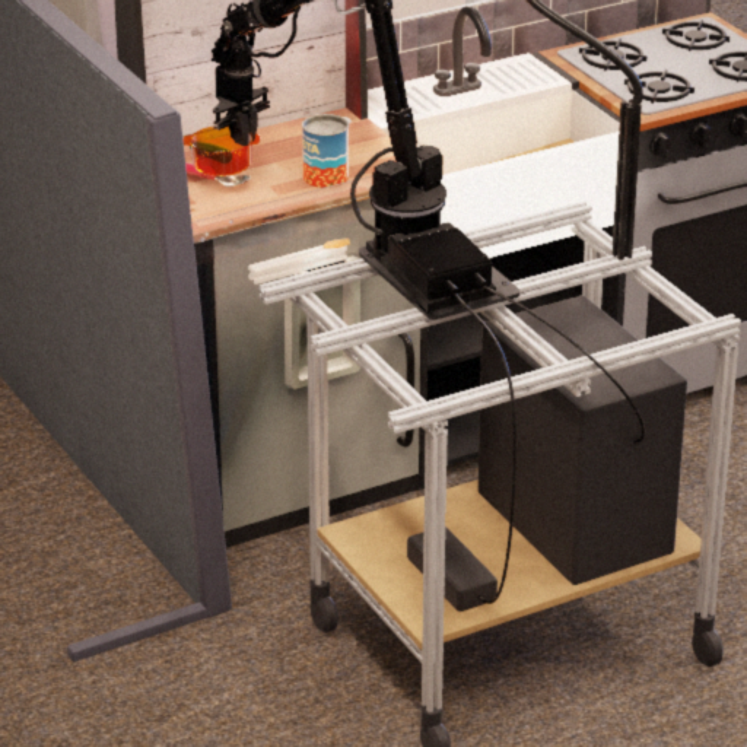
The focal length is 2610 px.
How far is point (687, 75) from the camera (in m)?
3.848
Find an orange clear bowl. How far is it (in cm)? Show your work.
Location: (232, 161)
Endpoints: (191, 151), (252, 151)
Apparent size = 252 − 191 = 61 px
Physical size ≈ 8.1 cm
Distance from the camera = focal length × physical size ÷ apparent size = 2610 × 8.1 ÷ 61 = 346.6 cm
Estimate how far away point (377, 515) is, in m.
3.508
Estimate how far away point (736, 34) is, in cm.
397.4
